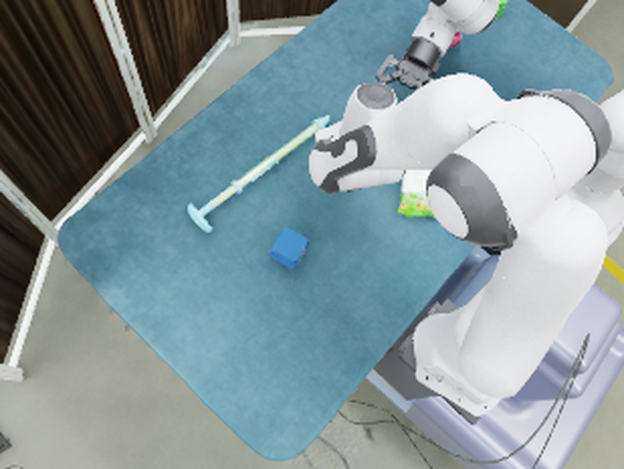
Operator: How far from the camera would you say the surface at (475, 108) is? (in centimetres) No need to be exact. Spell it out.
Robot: Sixty centimetres
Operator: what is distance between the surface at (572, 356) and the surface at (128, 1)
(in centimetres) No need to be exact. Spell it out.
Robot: One hundred forty-five centimetres
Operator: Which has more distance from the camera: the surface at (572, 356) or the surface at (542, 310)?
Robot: The surface at (572, 356)
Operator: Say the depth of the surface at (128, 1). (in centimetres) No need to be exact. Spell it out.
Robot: One hundred forty-six centimetres
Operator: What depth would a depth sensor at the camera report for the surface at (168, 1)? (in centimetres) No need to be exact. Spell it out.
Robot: One hundred sixty-three centimetres
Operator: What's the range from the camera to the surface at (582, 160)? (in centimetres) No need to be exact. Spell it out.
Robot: Fifty-five centimetres
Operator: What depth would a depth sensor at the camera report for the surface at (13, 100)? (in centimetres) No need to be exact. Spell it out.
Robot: One hundred thirty centimetres
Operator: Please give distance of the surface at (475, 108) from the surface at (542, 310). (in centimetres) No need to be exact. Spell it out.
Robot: Twenty-six centimetres
